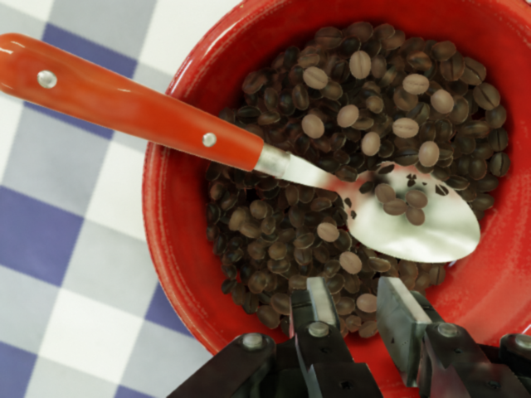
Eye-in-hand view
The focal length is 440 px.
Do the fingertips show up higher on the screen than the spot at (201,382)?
Yes
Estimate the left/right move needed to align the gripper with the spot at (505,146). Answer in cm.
6.5 cm right
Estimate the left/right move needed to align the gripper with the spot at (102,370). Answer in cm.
11.7 cm left
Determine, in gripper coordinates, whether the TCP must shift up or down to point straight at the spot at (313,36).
Up
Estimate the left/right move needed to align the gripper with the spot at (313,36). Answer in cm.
1.3 cm left
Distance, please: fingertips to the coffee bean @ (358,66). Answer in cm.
About 8.7 cm
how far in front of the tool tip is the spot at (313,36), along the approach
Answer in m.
About 0.030 m
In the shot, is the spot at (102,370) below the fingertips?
Yes
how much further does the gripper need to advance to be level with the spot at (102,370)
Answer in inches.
About 2.0 in
